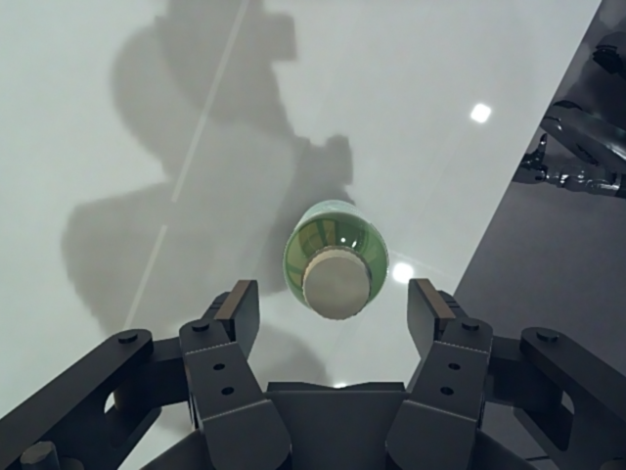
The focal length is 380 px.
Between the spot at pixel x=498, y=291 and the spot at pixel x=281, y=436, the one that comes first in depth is the spot at pixel x=281, y=436.
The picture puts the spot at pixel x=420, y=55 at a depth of 295 mm.
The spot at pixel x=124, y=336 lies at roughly 104 mm from the camera.
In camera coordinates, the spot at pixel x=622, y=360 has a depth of 1189 mm.
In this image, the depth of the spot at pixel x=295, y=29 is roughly 296 mm.
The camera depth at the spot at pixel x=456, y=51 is 293 mm.
